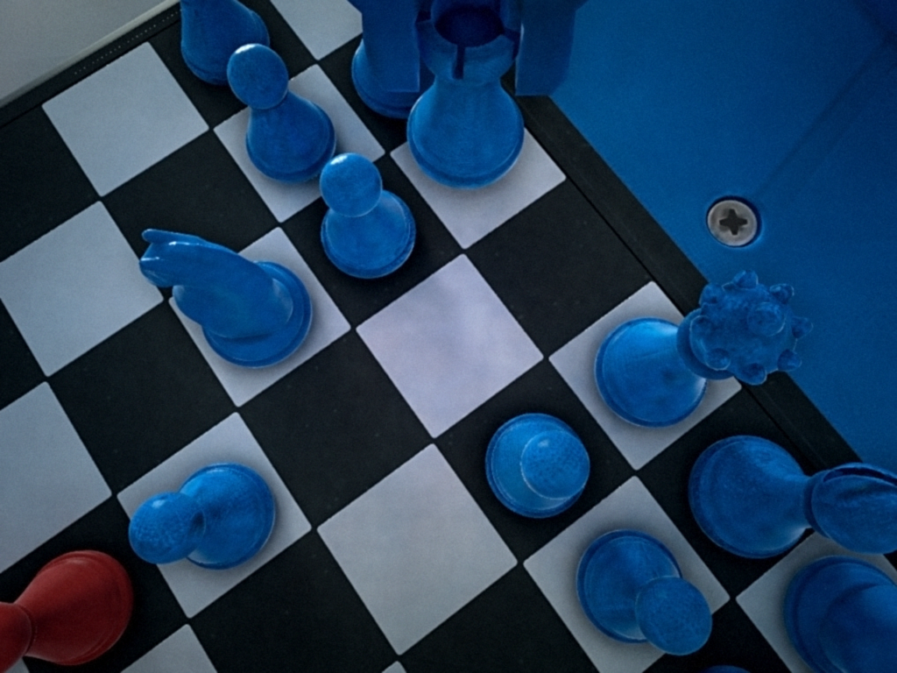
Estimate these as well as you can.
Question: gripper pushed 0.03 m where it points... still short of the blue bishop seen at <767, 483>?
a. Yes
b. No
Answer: b

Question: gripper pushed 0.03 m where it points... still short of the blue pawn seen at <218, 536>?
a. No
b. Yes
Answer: a

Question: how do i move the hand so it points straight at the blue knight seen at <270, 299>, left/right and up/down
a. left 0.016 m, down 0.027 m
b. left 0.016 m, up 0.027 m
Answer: a

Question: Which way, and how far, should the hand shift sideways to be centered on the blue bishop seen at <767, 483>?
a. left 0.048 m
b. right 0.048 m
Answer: b

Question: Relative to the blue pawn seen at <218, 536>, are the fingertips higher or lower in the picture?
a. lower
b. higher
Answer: b

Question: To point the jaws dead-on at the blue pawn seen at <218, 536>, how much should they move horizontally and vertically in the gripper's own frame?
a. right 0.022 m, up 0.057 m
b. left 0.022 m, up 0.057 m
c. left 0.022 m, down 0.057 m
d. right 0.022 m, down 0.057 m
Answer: c

